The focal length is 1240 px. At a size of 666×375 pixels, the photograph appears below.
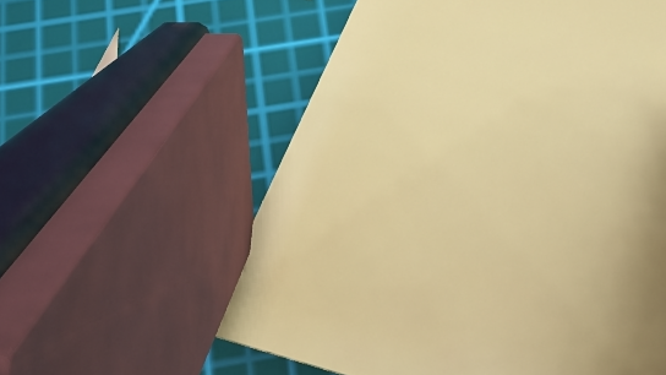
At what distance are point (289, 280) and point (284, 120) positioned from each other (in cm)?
6.5

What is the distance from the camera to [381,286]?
10.7cm

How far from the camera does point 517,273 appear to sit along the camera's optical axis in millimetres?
106

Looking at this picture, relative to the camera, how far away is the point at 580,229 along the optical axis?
0.353ft

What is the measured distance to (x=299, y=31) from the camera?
0.178m

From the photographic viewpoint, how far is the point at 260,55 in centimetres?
17.7

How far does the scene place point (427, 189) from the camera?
111 mm

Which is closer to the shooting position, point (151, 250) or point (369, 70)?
point (151, 250)

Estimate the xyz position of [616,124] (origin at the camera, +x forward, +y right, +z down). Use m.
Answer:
(0.112, 0.026, -0.006)

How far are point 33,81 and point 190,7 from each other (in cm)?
2.4

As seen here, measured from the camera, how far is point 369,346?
0.104 metres

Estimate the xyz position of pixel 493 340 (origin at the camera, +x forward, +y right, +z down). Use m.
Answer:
(0.104, 0.013, 0.013)

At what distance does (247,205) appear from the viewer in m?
0.108

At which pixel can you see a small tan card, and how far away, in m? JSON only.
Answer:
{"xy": [429, 170], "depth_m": 0.112}

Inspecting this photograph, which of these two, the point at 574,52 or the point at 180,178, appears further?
the point at 574,52

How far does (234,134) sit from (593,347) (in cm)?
3.5
